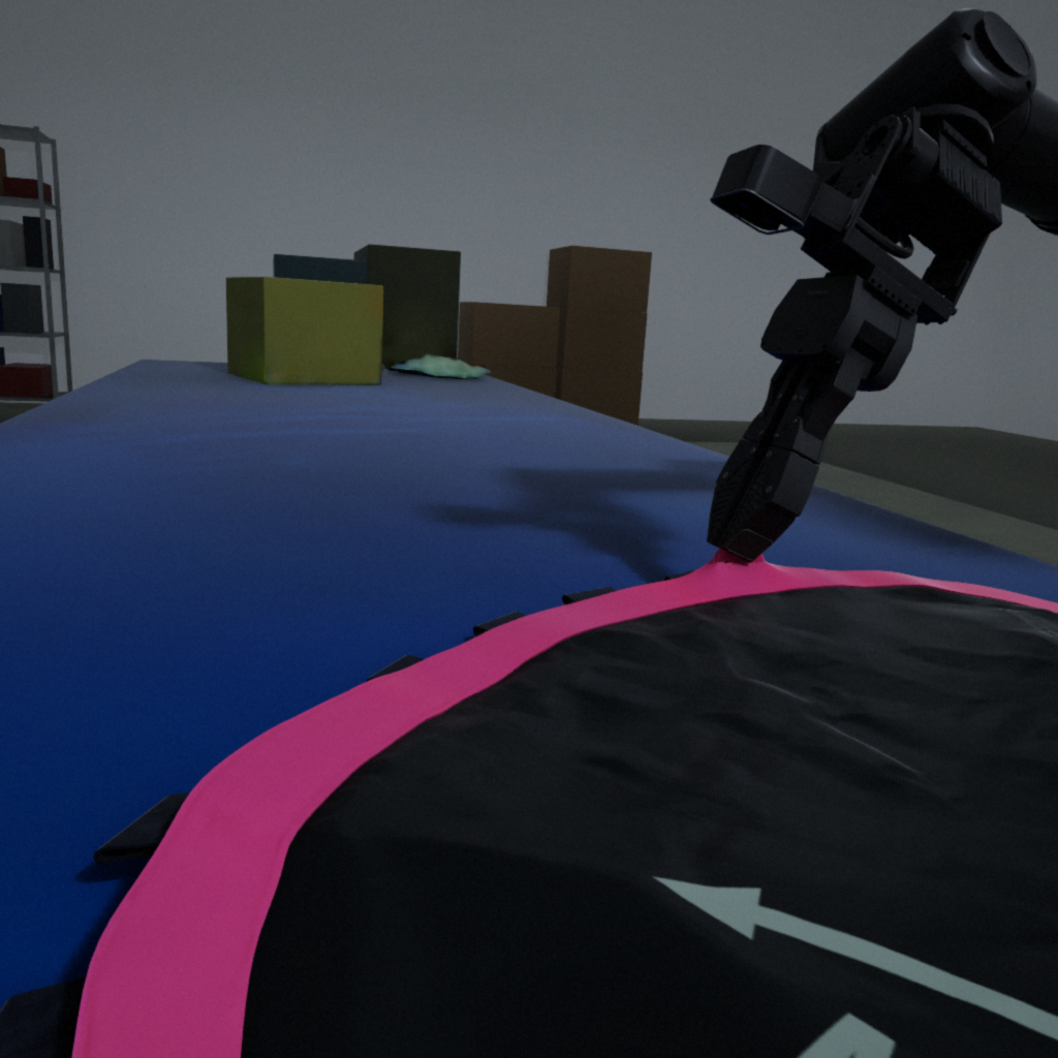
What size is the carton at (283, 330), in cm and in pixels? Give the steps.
Actual size: about 39.9 cm
Edge pixels: (227, 329), (382, 332)
Size in pixels = sqrt((382 - 227)^2 + (332 - 329)^2) = 155 px
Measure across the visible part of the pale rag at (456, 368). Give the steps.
Actual size: about 26.1 cm
Edge pixels: (401, 362), (490, 372)
Size in pixels = sqrt((490 - 401)^2 + (372 - 362)^2) = 90 px
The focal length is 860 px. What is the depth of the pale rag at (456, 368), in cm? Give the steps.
Distance from the camera = focal length * actual size / size in pixels = 860 * 26.1 / 90 = 249.4 cm
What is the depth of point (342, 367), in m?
2.085
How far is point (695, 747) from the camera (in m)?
0.378
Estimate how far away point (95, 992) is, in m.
0.202
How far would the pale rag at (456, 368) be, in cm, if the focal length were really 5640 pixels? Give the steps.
Distance from the camera = focal length * actual size / size in pixels = 5640 * 26.1 / 90 = 1635.6 cm
